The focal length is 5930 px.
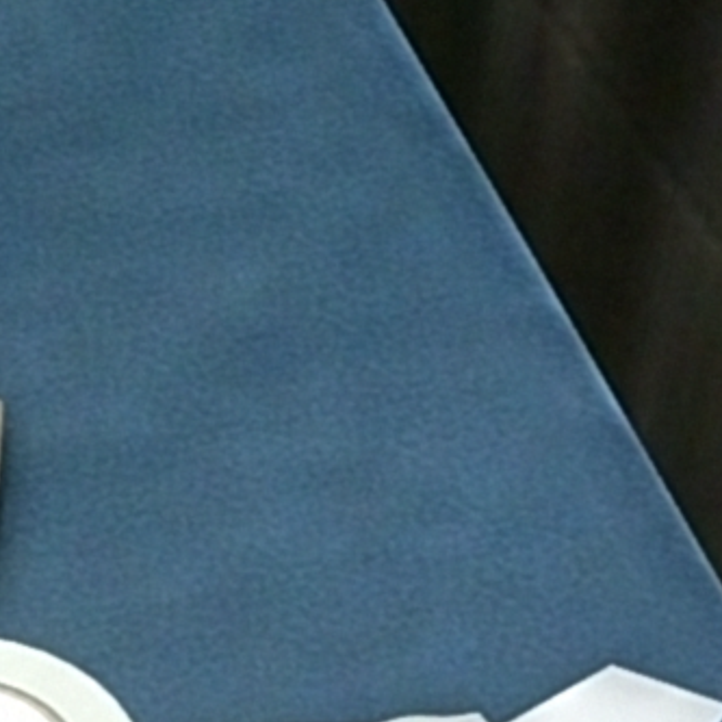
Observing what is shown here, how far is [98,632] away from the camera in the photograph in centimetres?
122.3

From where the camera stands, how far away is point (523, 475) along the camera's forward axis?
126.8cm

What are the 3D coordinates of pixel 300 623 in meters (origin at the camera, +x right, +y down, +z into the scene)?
(-0.013, 0.054, 1.230)

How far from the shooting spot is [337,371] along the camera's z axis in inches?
50.66

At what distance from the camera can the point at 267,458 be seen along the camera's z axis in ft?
4.151

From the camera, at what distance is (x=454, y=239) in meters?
1.322

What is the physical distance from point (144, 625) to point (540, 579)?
8.5 centimetres

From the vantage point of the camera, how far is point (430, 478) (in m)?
1.265

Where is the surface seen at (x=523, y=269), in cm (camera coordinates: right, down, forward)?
(3.6, -2.0, 131.6)

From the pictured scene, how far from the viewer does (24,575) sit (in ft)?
4.046

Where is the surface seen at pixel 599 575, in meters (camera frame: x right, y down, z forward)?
(0.050, 0.045, 1.248)

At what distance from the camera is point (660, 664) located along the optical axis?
1.230 metres

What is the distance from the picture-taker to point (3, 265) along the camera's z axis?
130.3cm

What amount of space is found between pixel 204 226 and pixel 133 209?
1.7cm
